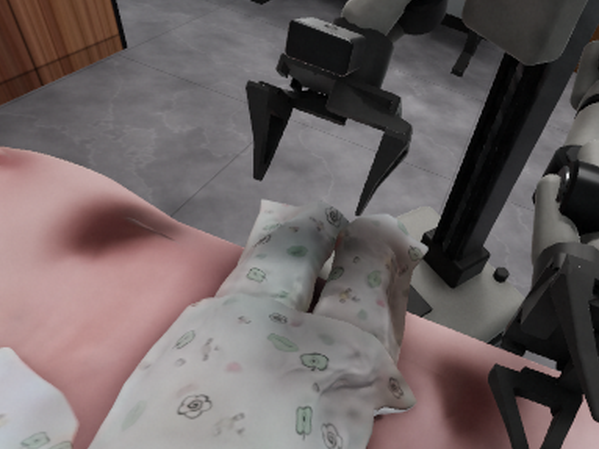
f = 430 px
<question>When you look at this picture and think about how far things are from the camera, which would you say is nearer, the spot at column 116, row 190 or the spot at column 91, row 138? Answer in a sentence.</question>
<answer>Comparing the spot at column 116, row 190 and the spot at column 91, row 138, the smaller distance from the camera belongs to the spot at column 116, row 190.</answer>
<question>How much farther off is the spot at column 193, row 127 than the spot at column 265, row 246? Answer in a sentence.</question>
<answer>The additional distance from the camera to the spot at column 193, row 127, beyond the spot at column 265, row 246, is 4.8 feet.</answer>
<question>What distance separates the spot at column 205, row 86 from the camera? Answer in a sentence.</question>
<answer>From where the picture was taken, the spot at column 205, row 86 is about 6.9 feet away.</answer>
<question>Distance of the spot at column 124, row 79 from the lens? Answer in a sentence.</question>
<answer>The distance between the lens and the spot at column 124, row 79 is 6.9 feet.</answer>
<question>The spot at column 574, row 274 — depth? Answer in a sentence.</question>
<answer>Looking through the camera, the spot at column 574, row 274 is about 0.7 feet away.</answer>
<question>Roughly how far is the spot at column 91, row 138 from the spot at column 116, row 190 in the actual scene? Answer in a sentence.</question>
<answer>The spot at column 91, row 138 and the spot at column 116, row 190 sit about 4.6 feet from each other.</answer>
